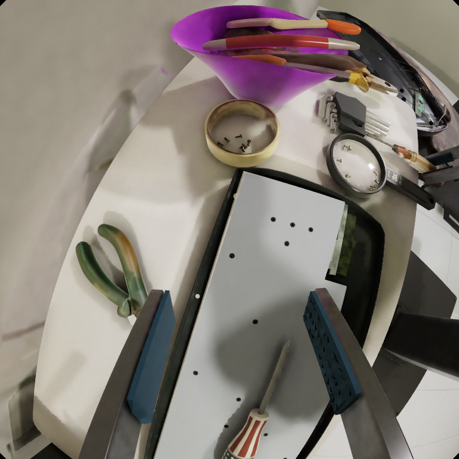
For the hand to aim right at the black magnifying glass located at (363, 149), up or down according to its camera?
Direction: up.

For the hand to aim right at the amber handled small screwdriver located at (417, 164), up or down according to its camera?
Direction: up.

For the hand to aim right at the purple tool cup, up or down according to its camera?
Direction: up.

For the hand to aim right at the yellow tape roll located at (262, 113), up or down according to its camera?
Direction: up.

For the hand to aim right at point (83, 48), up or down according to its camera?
Direction: up.

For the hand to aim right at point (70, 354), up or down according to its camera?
Direction: down.

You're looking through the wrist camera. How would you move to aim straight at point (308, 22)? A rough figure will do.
Translate 8 cm to the right and 22 cm up.

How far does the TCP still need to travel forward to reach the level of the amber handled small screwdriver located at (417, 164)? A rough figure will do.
Something like 17 cm.

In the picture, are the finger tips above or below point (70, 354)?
In the picture, the finger tips are above point (70, 354).

